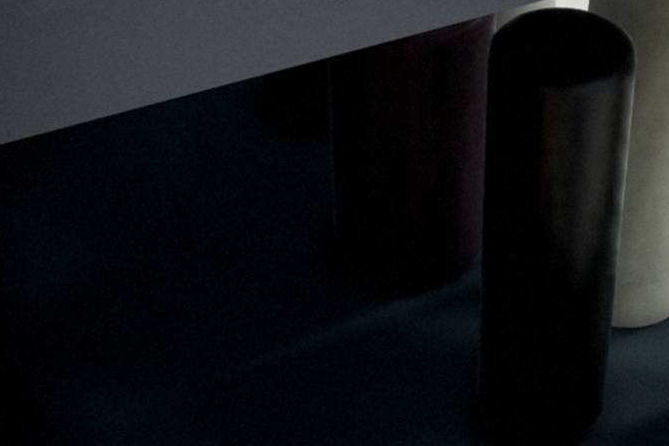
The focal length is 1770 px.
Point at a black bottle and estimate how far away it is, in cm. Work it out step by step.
Position in the image: (546, 220)
Opposite edges: (483, 222), (620, 228)
Apparent size = √((620 - 483)² + (228 - 222)²) = 137 px
Physical size ≈ 4.3 cm
Distance = focal length · physical size / apparent size = 1770 · 4.3 / 137 = 55.6 cm
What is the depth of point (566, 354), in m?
0.57
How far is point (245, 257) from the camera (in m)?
0.68
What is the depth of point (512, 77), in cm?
51.4
